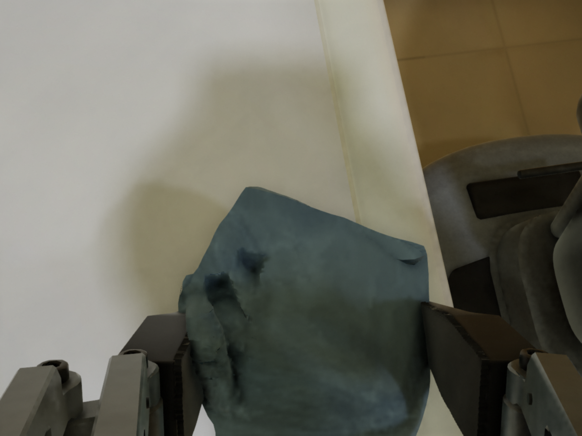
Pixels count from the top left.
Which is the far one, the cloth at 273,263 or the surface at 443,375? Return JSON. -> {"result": "cloth at 273,263"}
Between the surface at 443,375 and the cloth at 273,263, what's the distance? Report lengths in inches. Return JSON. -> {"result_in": 2.1}
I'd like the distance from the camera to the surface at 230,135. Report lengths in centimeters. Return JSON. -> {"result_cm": 23.4}
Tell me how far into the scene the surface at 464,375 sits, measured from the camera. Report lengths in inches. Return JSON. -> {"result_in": 4.4}
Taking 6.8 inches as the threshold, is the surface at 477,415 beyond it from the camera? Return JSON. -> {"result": false}
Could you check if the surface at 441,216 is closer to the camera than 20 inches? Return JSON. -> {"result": false}
